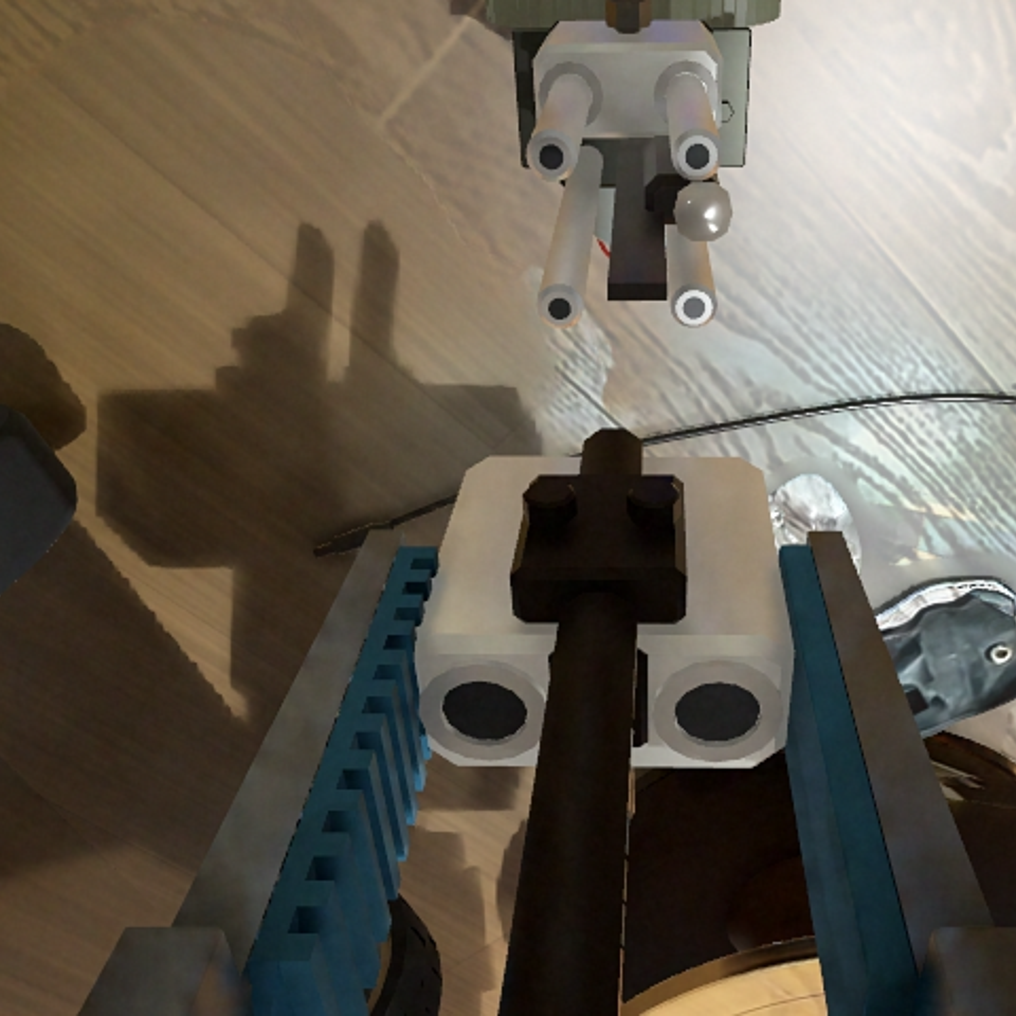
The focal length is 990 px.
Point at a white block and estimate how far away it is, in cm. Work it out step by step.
Pixel: (591, 564)
Edge pixels: (436, 752), (791, 690)
Apparent span = sqrt((791 - 436)^2 + (752 - 690)^2) = 360 px
Physical span: about 3.5 cm
Depth = focal length * physical span / apparent span = 990 * 3.5 / 360 = 9.6 cm
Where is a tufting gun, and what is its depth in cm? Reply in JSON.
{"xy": [672, 117], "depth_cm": 16.3}
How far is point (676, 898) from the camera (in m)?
0.645
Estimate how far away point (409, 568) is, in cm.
9.8
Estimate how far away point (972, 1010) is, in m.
0.054
